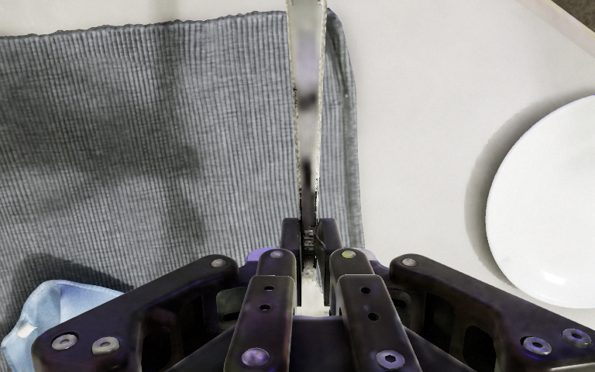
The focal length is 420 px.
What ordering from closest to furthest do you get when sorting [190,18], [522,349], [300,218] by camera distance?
[522,349]
[300,218]
[190,18]

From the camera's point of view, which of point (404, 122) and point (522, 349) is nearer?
point (522, 349)

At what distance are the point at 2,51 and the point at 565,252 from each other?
368 millimetres

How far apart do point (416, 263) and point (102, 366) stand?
89mm

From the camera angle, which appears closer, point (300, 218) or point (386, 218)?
point (300, 218)

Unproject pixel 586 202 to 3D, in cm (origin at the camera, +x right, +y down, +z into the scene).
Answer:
(18.0, 1.0, 25.9)

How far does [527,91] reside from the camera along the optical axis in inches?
9.80

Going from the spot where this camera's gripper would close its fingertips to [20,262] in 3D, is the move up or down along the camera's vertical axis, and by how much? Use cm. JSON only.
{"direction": "down", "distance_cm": 2.9}

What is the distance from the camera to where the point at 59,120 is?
256 mm

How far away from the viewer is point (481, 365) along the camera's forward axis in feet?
0.37

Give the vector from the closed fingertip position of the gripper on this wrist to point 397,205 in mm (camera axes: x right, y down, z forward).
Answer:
(60, -10, 89)

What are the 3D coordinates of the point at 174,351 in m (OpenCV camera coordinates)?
(-0.034, 0.046, 0.115)

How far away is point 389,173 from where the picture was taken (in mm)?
264

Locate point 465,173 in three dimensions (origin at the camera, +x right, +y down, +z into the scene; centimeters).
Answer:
(10.6, -0.8, 26.3)

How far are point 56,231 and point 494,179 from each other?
28.3 centimetres

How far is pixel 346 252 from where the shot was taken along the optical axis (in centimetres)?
13.5

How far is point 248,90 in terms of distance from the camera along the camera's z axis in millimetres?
249

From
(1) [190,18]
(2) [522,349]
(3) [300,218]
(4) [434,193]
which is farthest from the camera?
(4) [434,193]

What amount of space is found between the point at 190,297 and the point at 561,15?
25.3cm

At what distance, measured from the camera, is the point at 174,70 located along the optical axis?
0.798 feet

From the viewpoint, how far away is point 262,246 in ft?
0.91

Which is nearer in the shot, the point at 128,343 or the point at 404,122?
the point at 128,343

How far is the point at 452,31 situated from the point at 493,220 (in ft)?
0.38

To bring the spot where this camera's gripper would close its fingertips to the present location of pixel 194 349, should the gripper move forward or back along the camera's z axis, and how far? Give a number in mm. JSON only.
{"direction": "back", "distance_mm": 56}

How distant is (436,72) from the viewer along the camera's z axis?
0.25 meters

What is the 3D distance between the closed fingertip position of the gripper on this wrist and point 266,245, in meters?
0.10
